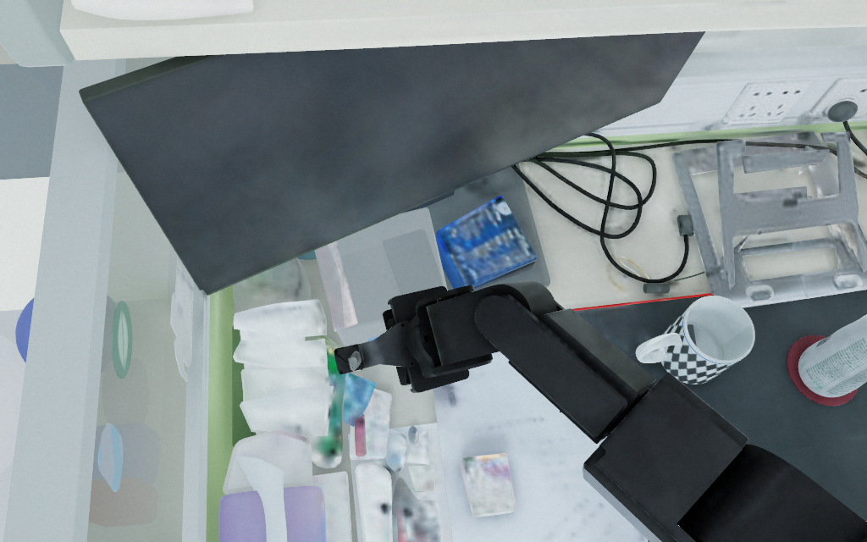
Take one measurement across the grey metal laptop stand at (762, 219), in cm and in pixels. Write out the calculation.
Real size ≈ 20.9 cm
Edge pixels: (693, 230), (858, 206)
Size in the image = √((858 - 693)² + (230 - 206)²) = 167 px
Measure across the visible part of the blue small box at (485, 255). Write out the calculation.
Real size ≈ 9.3 cm
Edge pixels: (463, 216), (500, 281)
Size in the image = √((500 - 463)² + (281 - 216)²) = 75 px
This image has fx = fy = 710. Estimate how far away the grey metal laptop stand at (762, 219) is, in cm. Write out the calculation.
Depth = focal length × real size / size in the image = 710 × 20.9 / 167 = 88.9 cm
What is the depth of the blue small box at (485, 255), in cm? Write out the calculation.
Depth = focal length × real size / size in the image = 710 × 9.3 / 75 = 88.0 cm
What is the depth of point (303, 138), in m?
0.547
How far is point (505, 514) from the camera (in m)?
0.772
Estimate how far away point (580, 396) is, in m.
0.576
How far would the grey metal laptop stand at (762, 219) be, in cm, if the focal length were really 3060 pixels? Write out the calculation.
Depth = focal length × real size / size in the image = 3060 × 20.9 / 167 = 383.0 cm
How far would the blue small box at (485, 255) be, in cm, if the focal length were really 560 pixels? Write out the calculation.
Depth = focal length × real size / size in the image = 560 × 9.3 / 75 = 69.4 cm
